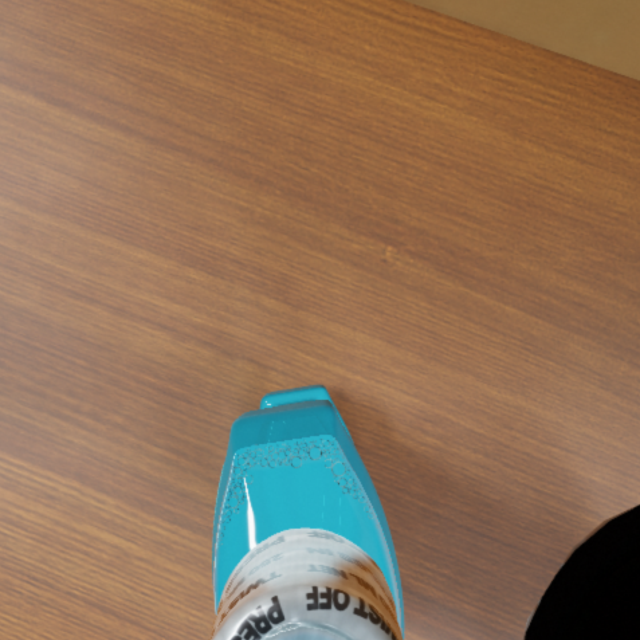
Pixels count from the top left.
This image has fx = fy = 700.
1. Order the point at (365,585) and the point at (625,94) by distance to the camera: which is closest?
The point at (365,585).
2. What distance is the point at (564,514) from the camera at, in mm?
277 millimeters.
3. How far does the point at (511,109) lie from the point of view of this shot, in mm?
284 millimeters.
